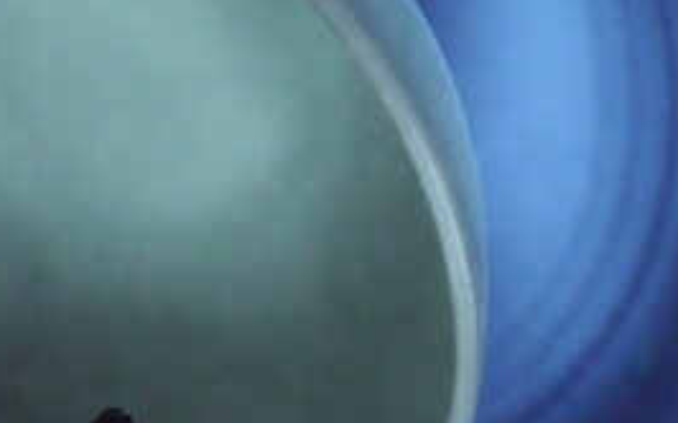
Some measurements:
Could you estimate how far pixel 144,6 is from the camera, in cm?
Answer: Approx. 21.6 cm
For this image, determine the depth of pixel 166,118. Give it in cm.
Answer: Approx. 22.5 cm
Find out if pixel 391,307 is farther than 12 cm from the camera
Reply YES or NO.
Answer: YES
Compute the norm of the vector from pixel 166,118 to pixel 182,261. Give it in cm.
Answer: Approx. 2.6 cm
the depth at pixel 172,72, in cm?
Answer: Approx. 22.0 cm
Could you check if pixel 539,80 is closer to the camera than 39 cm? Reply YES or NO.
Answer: YES
